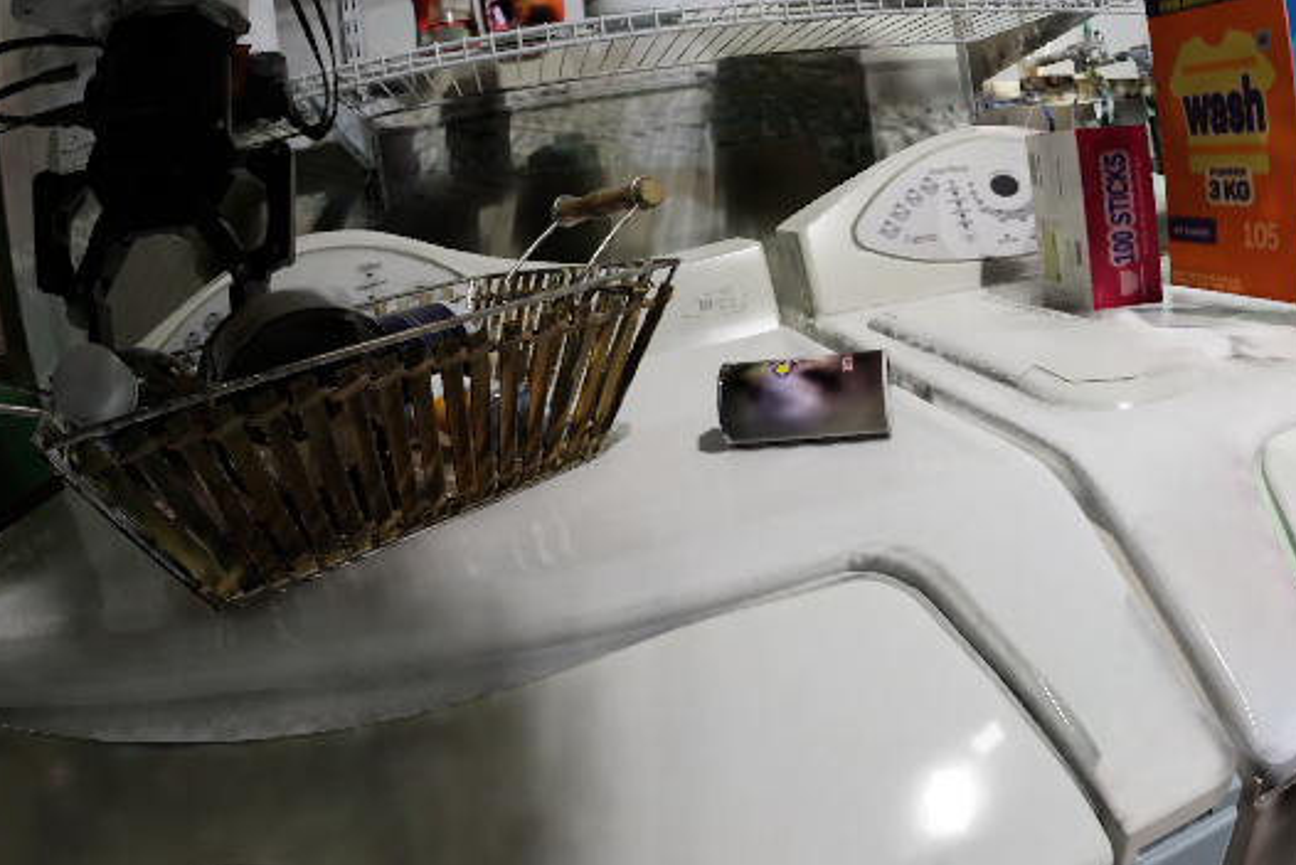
Let me know the depth of the basket at pixel 176,550. Report lengths in centimeters. -> 25.1
I'm about to grab the dark cylindrical container at pixel 774,393. How wide is it? Report lengths in centimeters. -> 4.2
How much distance separates the camera from the dark cylindrical container at pixel 774,393? Report lengths in centimeters. -> 40.1
What's the physical length of the dark cylindrical container at pixel 774,393? Report lengths in centimeters. -> 8.9
